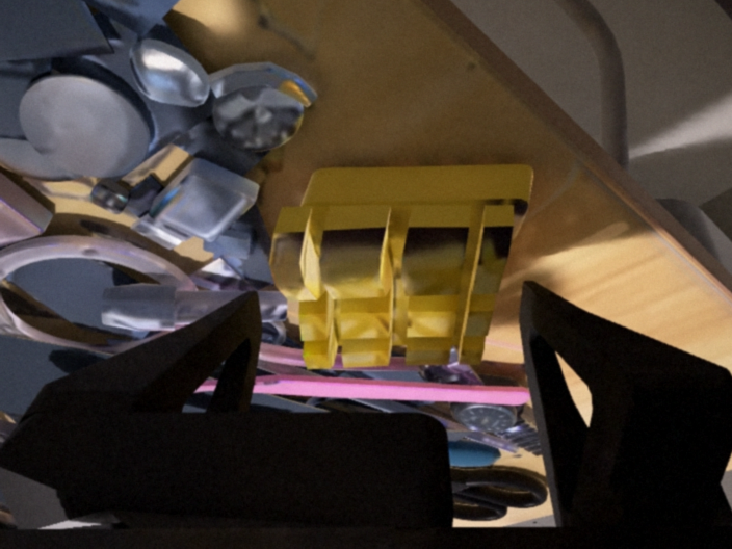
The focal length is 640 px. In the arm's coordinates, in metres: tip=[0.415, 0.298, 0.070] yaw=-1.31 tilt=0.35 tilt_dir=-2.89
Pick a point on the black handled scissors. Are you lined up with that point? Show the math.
Black handled scissors: pixel (468, 490)
Where the gripper would land: (390, 292)
Offset right in the picture ≈ 0.040 m
Offset up in the picture ≈ -0.192 m
Picture right, in the arm's axes = (cos(yaw), sin(yaw)) = (cos(-1.31), sin(-1.31)) = (0.258, -0.966)
Picture up, in the arm's axes = (-sin(yaw), cos(yaw)) = (0.966, 0.258)
Move = offset right * picture right + offset up * picture up = 0.040 * (0.258, -0.966) + (-0.192) * (0.966, 0.258) = (-0.175, -0.088) m
Target = tip + move = (0.415, 0.298) + (-0.175, -0.088) = (0.240, 0.210) m
Length of the move = sqrt((-0.175)^2 + (-0.088)^2) = 0.196 m
Lined up (within 0.02 m)? 0.196 >= 0.02, so no
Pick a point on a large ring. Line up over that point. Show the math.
Large ring: pixel (112, 254)
Where the gripper would land: (390, 292)
Offset right in the picture ≈ -0.079 m
Offset up in the picture ≈ 0.010 m
Picture right, in the arm's axes = (cos(yaw), sin(yaw)) = (cos(-1.31), sin(-1.31)) = (0.258, -0.966)
Picture up, in the arm's axes = (-sin(yaw), cos(yaw)) = (0.966, 0.258)
Move = offset right * picture right + offset up * picture up = -0.079 * (0.258, -0.966) + 0.010 * (0.966, 0.258) = (-0.011, 0.079) m
Target = tip + move = (0.415, 0.298) + (-0.011, 0.079) = (0.404, 0.377) m
Length of the move = sqrt((-0.011)^2 + 0.079^2) = 0.080 m
Lined up already (within 0.02 m)? 0.080 >= 0.02, so no
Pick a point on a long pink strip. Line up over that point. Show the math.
Long pink strip: pixel (370, 391)
Where the gripper would land: (390, 292)
Offset right in the picture ≈ -0.007 m
Offset up in the picture ≈ -0.062 m
Picture right, in the arm's axes = (cos(yaw), sin(yaw)) = (cos(-1.31), sin(-1.31)) = (0.258, -0.966)
Picture up, in the arm's axes = (-sin(yaw), cos(yaw)) = (0.966, 0.258)
Move = offset right * picture right + offset up * picture up = -0.007 * (0.258, -0.966) + (-0.062) * (0.966, 0.258) = (-0.062, -0.009) m
Target = tip + move = (0.415, 0.298) + (-0.062, -0.009) = (0.353, 0.289) m
Length of the move = sqrt((-0.062)^2 + (-0.009)^2) = 0.063 m
Lined up already (within 0.02 m)? 0.063 >= 0.02, so no
